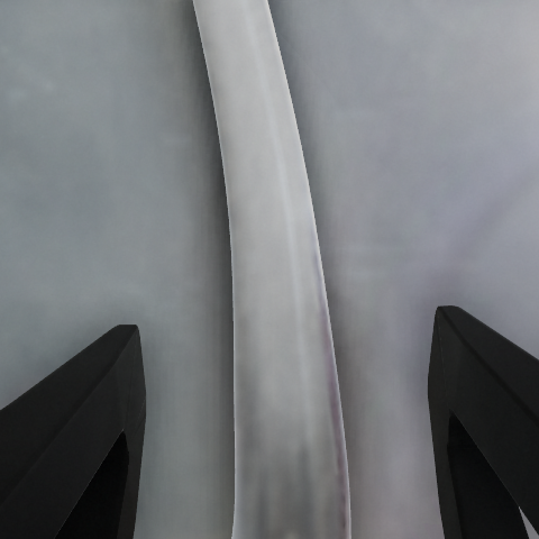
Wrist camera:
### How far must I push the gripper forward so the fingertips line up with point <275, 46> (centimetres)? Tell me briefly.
Something like 2.0 cm.

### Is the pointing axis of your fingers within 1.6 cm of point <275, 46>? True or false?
false

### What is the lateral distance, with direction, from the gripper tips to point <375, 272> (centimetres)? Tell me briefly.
Close to 1.4 cm right.

